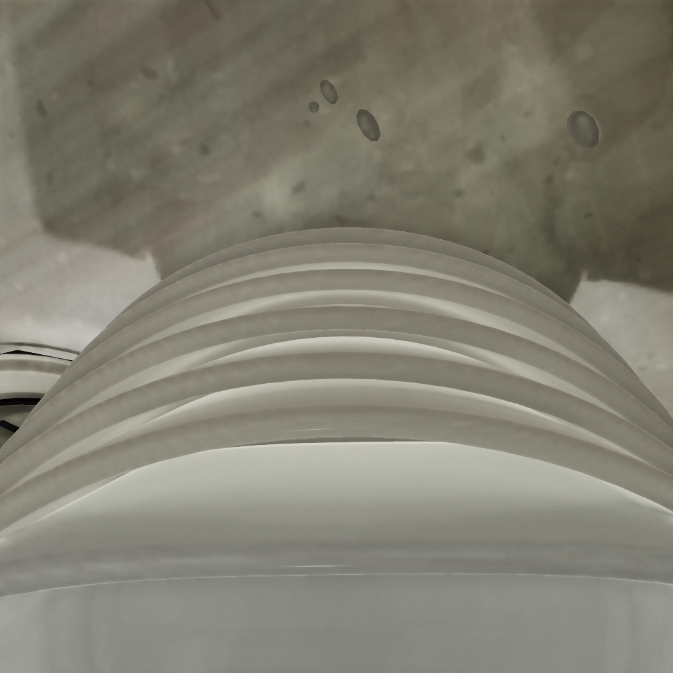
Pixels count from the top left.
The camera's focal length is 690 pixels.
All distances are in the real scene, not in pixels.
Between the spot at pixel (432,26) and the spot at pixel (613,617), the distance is 4.2 inches.
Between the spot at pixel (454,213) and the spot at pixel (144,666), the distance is 4.0 inches.
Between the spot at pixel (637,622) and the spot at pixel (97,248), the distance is 4.8 inches.
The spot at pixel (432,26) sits 5.1 inches from the camera.
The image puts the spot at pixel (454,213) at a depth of 5.6 inches.
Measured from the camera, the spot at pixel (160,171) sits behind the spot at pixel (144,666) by 2.5 inches.
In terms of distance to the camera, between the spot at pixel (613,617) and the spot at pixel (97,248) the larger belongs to the spot at pixel (97,248).
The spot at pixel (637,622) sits 2.8 inches from the camera.
